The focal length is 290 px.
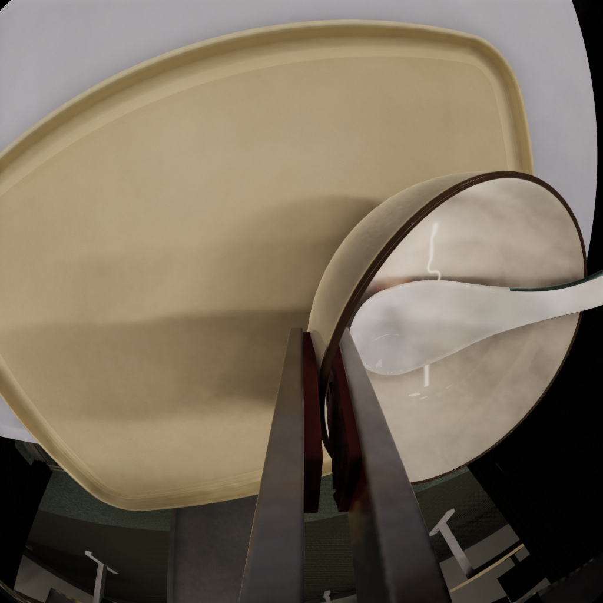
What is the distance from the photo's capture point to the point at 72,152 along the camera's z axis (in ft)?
0.30

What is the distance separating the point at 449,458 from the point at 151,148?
18.8 centimetres

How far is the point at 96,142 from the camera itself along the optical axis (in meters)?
0.09

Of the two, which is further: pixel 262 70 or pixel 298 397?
pixel 262 70

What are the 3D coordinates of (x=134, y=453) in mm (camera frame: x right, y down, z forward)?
(-118, 107, 160)

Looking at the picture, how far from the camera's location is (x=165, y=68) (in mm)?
83

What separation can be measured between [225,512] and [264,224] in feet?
1.18

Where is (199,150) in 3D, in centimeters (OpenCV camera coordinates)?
(-4.3, -6.4, 10.6)

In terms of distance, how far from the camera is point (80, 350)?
12.6 cm

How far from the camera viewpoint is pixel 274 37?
0.279 ft

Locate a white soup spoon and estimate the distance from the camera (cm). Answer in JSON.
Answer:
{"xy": [414, 317], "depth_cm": 12.3}

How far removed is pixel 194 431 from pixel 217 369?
0.05 m

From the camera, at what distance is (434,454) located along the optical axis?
0.11m

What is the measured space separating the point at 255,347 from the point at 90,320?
9.0 centimetres

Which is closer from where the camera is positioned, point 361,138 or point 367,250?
point 367,250

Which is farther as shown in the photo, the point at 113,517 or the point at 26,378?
the point at 113,517

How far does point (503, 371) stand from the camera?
0.383ft

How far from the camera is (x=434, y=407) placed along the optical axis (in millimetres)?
128
